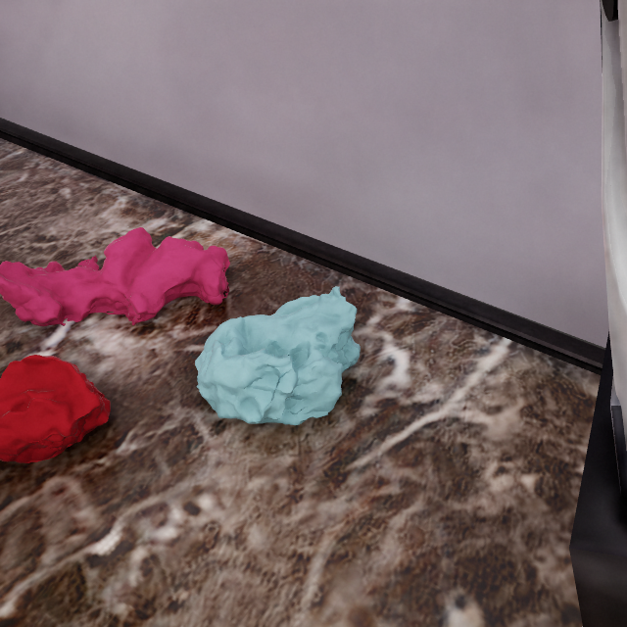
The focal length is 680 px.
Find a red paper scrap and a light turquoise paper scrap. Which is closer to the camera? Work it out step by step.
Red paper scrap: at (50, 391), depth ≈ 22.9 cm
Light turquoise paper scrap: at (293, 345), depth ≈ 25.3 cm
Compare the depths: 22.9 < 25.3
Answer: red paper scrap
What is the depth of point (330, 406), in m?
0.252
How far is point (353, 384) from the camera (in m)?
0.267
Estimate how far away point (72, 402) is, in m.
0.233
